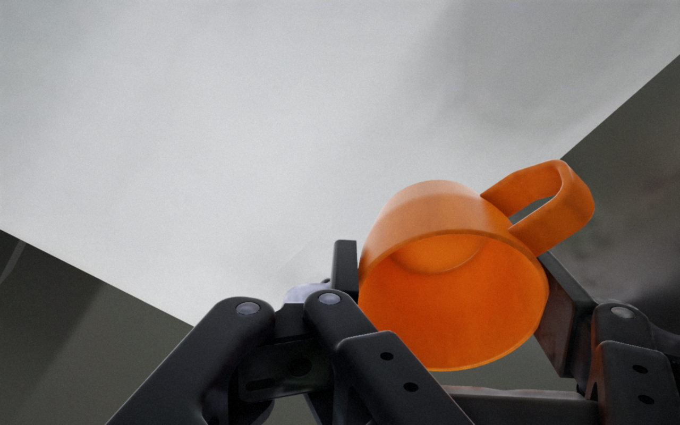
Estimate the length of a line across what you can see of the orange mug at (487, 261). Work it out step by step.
Actual size ≈ 5.3 cm
Edges: (381, 209), (549, 292)
Size in pixels = √((549 - 381)² + (292 - 209)²) = 187 px
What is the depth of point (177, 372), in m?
0.094
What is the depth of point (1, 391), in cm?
157.3
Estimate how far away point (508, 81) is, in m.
0.252
